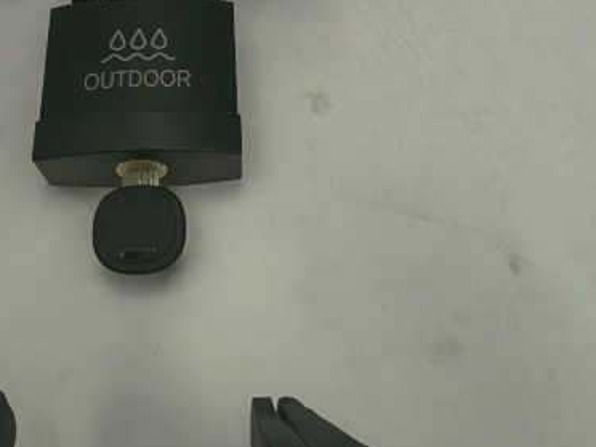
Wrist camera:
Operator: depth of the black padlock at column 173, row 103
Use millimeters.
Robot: 169 mm
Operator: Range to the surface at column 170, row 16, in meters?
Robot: 0.178 m
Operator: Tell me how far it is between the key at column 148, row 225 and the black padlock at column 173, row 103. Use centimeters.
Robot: 3.3 cm
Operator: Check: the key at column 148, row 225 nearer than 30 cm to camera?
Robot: yes
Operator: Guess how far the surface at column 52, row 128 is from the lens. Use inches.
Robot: 6.5 in
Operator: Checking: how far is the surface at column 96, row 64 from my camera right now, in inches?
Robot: 6.7 in
